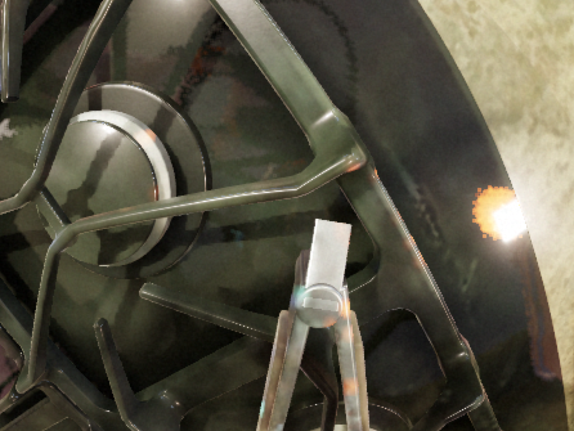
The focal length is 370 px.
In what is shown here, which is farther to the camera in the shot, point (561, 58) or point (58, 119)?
point (561, 58)

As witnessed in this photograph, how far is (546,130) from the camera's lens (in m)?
0.163

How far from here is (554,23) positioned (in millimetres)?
146

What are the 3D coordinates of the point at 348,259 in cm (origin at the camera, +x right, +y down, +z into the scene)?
(3.1, 2.2, 18.4)

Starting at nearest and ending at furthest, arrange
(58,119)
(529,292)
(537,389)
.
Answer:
(58,119), (529,292), (537,389)

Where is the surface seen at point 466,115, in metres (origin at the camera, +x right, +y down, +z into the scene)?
(0.086, -0.051, 0.161)

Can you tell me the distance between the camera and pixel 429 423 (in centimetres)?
15.0

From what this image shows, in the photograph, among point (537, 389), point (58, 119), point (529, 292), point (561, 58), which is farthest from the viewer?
point (537, 389)

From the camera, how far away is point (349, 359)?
0.102 m

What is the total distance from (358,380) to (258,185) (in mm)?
72

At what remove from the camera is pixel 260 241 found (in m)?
0.183

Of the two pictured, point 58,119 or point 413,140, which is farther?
point 413,140

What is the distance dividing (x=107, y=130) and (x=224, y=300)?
10.6cm

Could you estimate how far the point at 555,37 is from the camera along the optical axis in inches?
5.83

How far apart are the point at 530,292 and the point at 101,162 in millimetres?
241

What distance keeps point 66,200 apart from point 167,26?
0.094 metres

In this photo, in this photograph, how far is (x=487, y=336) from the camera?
194mm

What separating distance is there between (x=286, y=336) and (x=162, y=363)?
0.136 meters

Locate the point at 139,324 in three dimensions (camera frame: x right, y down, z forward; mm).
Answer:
(-88, 63, 200)

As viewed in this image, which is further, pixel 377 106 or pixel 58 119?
pixel 377 106

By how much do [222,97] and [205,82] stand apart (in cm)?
1.1

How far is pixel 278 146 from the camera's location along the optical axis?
17.0cm

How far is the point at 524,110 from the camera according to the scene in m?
0.161
